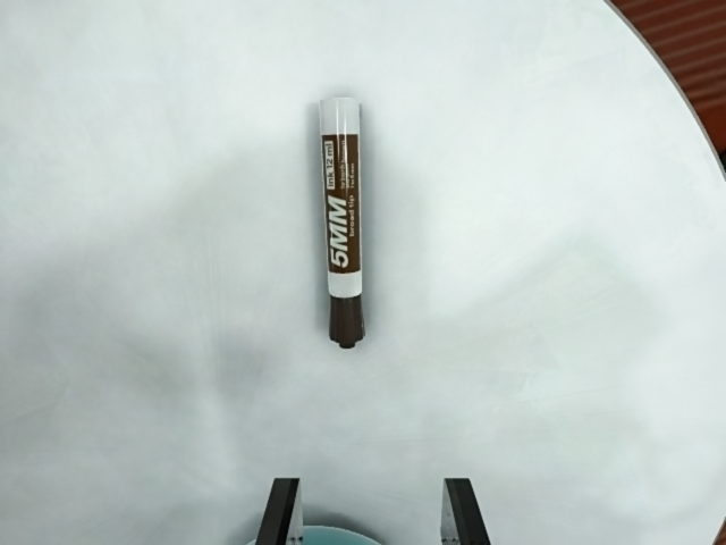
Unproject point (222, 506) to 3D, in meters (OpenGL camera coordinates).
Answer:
(-0.087, -0.146, -0.274)

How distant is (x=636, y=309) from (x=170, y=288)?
247mm

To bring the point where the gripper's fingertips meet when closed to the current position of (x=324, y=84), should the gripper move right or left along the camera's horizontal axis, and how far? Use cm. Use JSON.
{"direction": "left", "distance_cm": 2.0}

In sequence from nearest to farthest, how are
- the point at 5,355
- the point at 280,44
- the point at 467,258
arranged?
1. the point at 280,44
2. the point at 467,258
3. the point at 5,355

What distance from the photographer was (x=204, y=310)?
239 millimetres

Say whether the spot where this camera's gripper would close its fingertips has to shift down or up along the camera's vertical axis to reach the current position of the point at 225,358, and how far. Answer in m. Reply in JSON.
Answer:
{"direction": "up", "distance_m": 0.022}

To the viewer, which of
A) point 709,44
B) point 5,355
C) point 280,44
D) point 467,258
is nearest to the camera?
point 280,44

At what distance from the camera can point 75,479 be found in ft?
0.89

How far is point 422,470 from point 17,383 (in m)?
0.24

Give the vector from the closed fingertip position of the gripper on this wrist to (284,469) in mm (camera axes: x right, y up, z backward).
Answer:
(-50, -49, -130)

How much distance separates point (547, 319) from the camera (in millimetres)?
233

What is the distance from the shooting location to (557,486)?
0.26 meters

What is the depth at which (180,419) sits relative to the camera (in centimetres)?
25.8

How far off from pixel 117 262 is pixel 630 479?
12.40 inches

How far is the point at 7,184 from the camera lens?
22.4cm

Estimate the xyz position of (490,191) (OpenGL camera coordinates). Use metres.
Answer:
(0.063, 0.040, -0.216)

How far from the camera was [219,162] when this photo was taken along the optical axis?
0.712 ft

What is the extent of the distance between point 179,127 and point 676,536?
36.7 centimetres

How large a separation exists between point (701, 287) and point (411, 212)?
0.506 feet

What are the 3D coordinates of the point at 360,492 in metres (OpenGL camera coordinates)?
(-0.002, -0.134, -0.267)

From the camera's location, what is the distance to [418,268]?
22.8 centimetres

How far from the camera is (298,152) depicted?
0.703 ft

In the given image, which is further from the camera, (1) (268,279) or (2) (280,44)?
(1) (268,279)

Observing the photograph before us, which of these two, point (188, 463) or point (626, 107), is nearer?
point (626, 107)

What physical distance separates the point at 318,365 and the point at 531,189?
0.476 feet

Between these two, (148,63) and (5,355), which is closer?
(148,63)

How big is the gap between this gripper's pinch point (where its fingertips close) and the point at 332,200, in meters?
0.12
